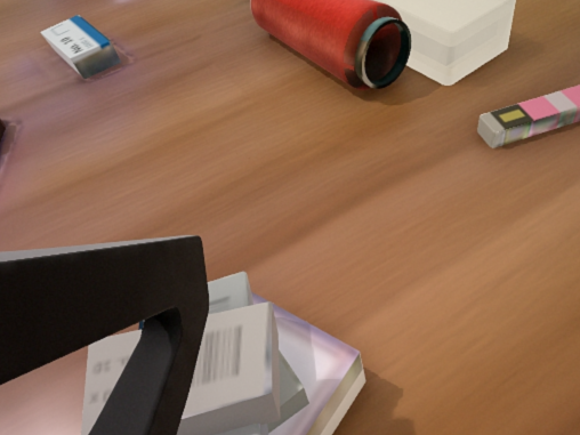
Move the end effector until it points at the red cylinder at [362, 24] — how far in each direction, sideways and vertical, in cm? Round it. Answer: left by 1, up by 3
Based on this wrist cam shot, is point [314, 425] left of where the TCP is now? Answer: Yes.
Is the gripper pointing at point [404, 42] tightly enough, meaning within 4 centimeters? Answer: Yes.
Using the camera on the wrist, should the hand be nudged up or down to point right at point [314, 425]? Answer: down
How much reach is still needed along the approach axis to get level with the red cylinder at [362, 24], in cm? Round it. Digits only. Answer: 24
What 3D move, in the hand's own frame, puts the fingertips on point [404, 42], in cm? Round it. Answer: right by 2, up by 2, forward by 26
